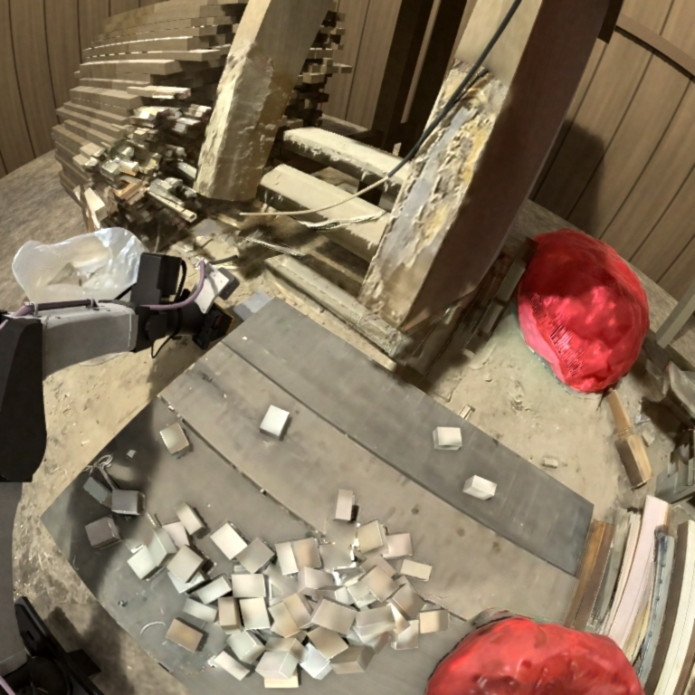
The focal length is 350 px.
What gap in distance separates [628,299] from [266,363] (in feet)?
2.162

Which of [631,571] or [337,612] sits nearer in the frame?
[337,612]

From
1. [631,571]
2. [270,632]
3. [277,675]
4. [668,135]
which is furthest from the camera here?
[668,135]

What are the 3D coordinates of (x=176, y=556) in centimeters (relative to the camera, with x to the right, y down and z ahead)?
(-17.9, 21.9, 28.7)

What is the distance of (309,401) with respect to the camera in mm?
466

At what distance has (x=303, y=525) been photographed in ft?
1.203

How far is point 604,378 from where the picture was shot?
1.838 ft

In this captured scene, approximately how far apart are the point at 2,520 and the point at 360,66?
1901mm

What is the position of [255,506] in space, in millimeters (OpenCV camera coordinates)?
(-108, 188, 370)

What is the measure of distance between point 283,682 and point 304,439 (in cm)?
30.4

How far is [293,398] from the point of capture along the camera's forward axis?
46.4 cm

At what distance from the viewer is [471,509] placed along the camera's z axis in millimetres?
406

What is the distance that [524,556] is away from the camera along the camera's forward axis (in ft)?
1.218

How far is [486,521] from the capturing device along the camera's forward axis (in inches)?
15.67

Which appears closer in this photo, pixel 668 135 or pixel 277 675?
pixel 277 675

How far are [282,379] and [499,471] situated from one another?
0.339 meters

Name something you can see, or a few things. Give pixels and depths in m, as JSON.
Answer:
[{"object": "brown wooden strip", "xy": [591, 575], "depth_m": 0.341}, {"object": "block", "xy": [184, 513], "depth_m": 0.323}, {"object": "short wooden bar", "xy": [637, 465], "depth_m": 0.492}, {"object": "red bag", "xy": [574, 271], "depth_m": 0.541}]

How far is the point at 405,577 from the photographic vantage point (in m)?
0.330
